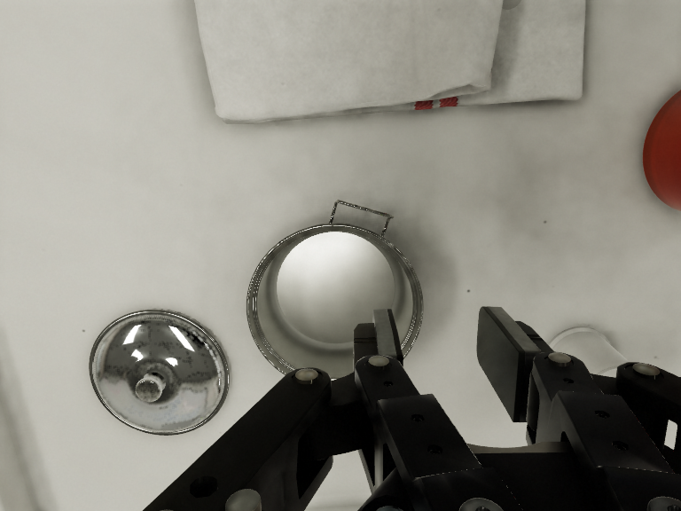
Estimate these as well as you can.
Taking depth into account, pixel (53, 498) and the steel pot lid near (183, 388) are 5.8 inches apart.
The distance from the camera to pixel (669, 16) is 10.3 inches.
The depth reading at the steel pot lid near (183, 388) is 12.1 inches.
